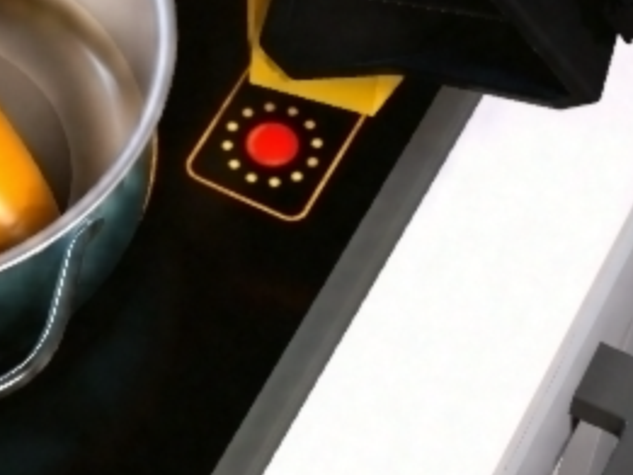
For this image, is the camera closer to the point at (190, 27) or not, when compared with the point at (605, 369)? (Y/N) Y
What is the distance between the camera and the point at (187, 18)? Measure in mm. about 570 millimetres
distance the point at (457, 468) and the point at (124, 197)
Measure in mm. about 87 millimetres
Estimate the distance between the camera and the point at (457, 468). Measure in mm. about 520 millimetres
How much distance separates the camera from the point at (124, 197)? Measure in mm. about 506 millimetres
